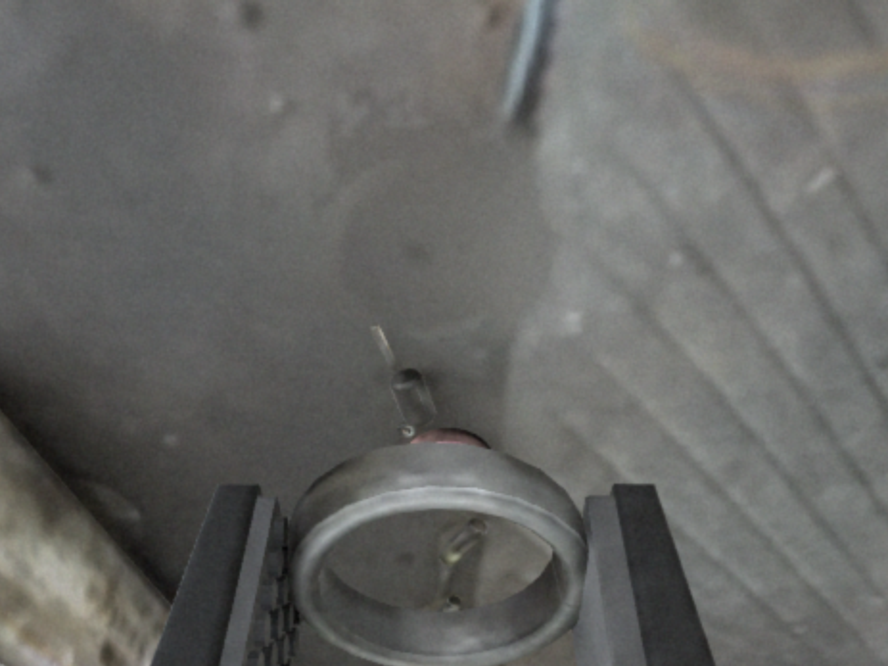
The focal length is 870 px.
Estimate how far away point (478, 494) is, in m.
0.08
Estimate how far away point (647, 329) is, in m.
0.17
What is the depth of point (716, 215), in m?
0.15
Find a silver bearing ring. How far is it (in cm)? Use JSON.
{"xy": [532, 613], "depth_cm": 10.1}
